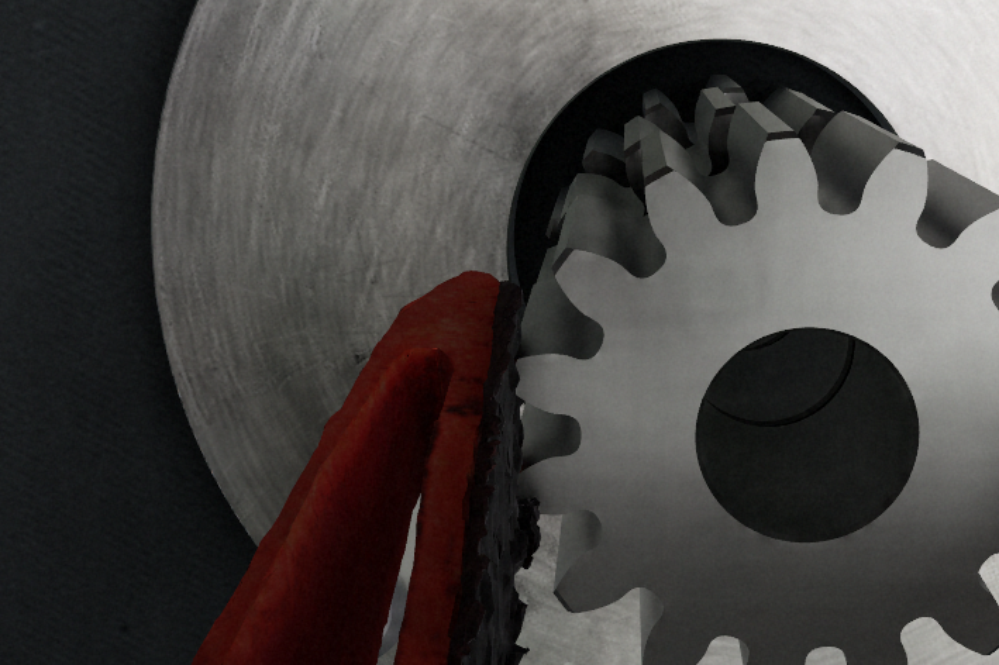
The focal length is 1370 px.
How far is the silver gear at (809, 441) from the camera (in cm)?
9.7
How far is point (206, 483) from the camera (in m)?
0.180
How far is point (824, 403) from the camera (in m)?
0.124
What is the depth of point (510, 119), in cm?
16.4
